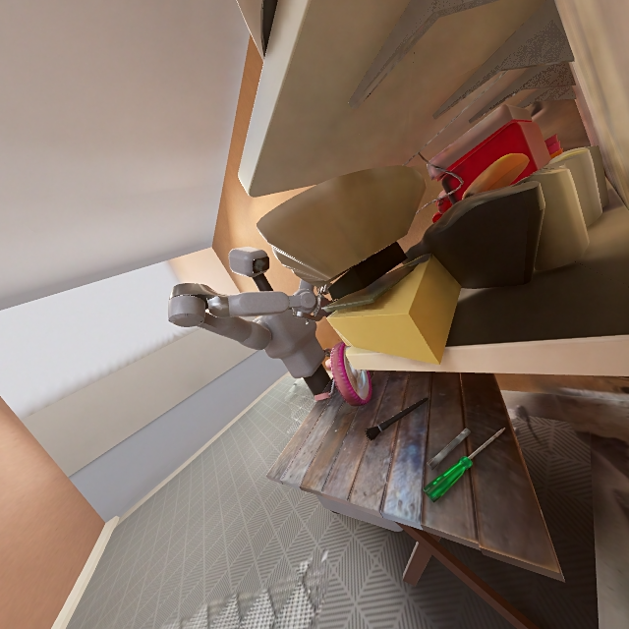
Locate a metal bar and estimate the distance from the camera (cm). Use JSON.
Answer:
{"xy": [434, 460], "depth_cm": 40.9}

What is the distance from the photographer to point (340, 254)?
0.242m

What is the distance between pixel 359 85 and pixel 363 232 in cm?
17.2

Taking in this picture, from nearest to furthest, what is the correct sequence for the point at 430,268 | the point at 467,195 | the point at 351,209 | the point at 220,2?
the point at 351,209, the point at 430,268, the point at 467,195, the point at 220,2

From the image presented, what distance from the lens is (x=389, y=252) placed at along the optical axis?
0.352 metres

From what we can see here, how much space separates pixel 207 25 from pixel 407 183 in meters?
1.972

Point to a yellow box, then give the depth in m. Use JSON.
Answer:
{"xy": [392, 321], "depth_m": 0.219}

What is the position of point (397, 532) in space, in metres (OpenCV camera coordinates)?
(0.377, 0.989, 0.912)

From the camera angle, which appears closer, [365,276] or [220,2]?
[365,276]

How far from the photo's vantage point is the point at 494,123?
0.436 meters

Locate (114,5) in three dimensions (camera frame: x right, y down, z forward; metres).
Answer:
(-0.972, -1.502, 0.976)

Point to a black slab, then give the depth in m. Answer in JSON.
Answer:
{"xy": [356, 282], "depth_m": 0.314}

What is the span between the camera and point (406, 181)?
0.823 feet

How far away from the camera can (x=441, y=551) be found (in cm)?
57.9

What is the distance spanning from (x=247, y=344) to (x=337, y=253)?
666mm

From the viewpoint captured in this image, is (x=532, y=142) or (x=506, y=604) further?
(x=506, y=604)

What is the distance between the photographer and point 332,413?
750 mm

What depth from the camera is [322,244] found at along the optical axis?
0.736 ft

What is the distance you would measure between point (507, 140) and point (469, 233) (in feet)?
1.318

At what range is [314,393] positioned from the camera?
1066 millimetres
